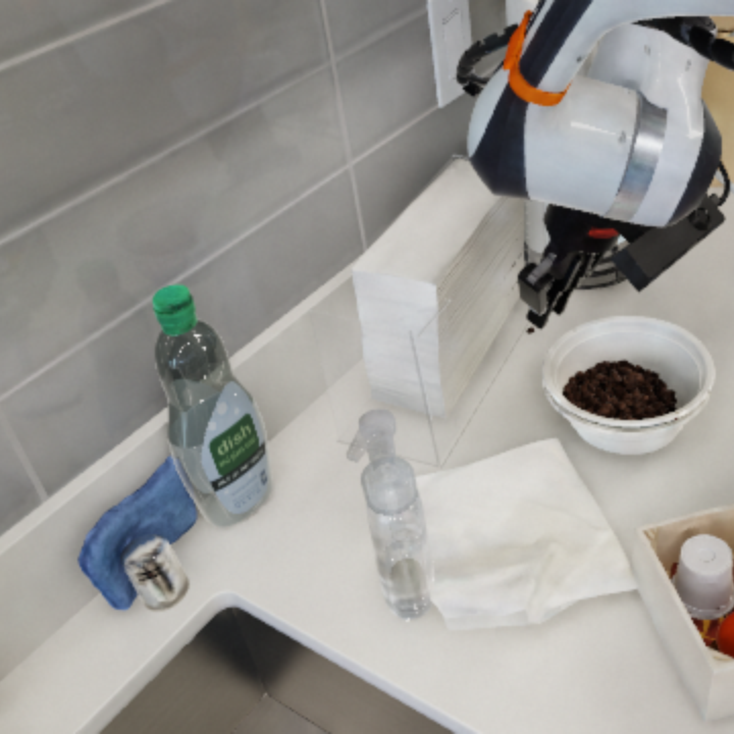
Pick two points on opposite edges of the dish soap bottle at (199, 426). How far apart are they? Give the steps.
Physical size ≈ 7.8 cm
Edges: (167, 437), (257, 407)
Size in pixels = √((257 - 167)² + (437 - 407)²) = 95 px
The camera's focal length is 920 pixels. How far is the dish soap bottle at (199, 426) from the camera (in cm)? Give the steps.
Depth = focal length · physical size / size in pixels = 920 · 7.8 / 95 = 75.5 cm
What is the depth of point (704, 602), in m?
0.675
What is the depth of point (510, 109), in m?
0.622
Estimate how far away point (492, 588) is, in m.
0.698
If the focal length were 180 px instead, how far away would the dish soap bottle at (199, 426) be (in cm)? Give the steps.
Depth = focal length · physical size / size in pixels = 180 · 7.8 / 95 = 14.8 cm
